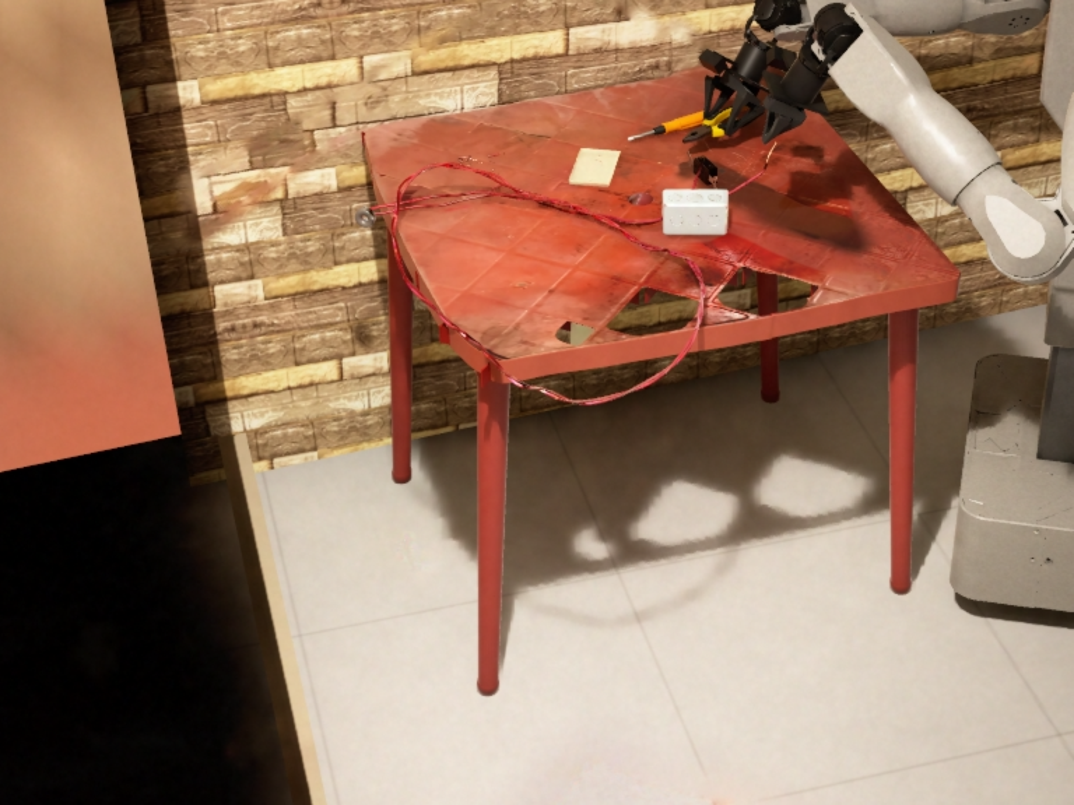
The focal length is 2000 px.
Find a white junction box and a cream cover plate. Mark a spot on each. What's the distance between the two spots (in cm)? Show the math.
White junction box: at (697, 208), depth ≈ 325.1 cm
Cream cover plate: at (583, 171), depth ≈ 345.7 cm
Offset in the image plane ≈ 19.9 cm
Depth offset = 345.7 - 325.1 = 20.6 cm
Straight-line distance = √(offset in the image plane² + depth offset²) = √(19.9² + 20.6²) = 28.6 cm
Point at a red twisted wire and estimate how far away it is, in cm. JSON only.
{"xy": [488, 355], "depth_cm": 299.8}
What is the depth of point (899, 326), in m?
3.29
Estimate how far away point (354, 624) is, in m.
3.64
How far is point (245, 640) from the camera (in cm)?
361.9
